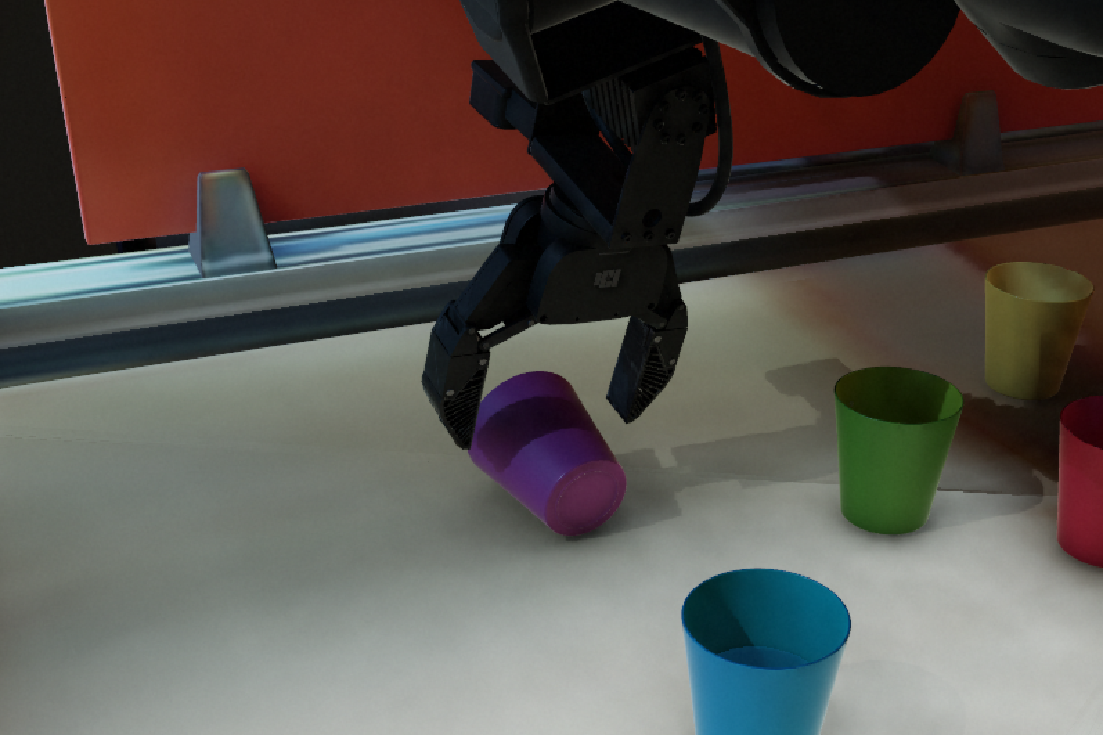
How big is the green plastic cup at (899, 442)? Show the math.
True size ≈ 10.1 cm
Opposite edges: (899, 367), (899, 533)
Size in the image = 533 - 367 = 166 px
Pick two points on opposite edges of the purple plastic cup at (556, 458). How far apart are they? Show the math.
True size ≈ 10.2 cm
Opposite edges: (490, 391), (612, 514)
Size in the image = √((612 - 490)² + (514 - 391)²) = 173 px
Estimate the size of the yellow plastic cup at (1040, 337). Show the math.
True size ≈ 10.1 cm
Opposite edges: (1040, 262), (1040, 400)
Size in the image = 400 - 262 = 138 px
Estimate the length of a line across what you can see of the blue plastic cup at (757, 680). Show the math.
True size ≈ 6.5 cm
Opposite edges: (686, 659), (828, 701)
Size in the image = √((828 - 686)² + (701 - 659)²) = 148 px
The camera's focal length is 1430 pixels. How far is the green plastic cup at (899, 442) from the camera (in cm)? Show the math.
Distance = focal length × true size / size in the image = 1430 × 10.1 / 166 = 87.0 cm
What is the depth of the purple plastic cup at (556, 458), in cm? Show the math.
Distance = focal length × true size / size in the image = 1430 × 10.2 / 173 = 84.3 cm
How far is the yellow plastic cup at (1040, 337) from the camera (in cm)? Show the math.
Distance = focal length × true size / size in the image = 1430 × 10.1 / 138 = 104.7 cm
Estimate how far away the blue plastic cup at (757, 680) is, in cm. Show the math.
Distance = focal length × true size / size in the image = 1430 × 6.5 / 148 = 62.8 cm
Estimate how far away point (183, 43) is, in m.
0.964
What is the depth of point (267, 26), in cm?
98.5
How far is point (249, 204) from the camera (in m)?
1.022
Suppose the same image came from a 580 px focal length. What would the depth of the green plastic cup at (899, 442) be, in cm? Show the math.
Distance = focal length × true size / size in the image = 580 × 10.1 / 166 = 35.3 cm
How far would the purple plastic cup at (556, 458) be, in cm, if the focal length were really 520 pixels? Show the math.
Distance = focal length × true size / size in the image = 520 × 10.2 / 173 = 30.7 cm
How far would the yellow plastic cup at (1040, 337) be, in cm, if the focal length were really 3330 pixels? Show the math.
Distance = focal length × true size / size in the image = 3330 × 10.1 / 138 = 243.7 cm
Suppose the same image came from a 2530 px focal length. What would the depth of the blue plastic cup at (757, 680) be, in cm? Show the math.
Distance = focal length × true size / size in the image = 2530 × 6.5 / 148 = 111.1 cm
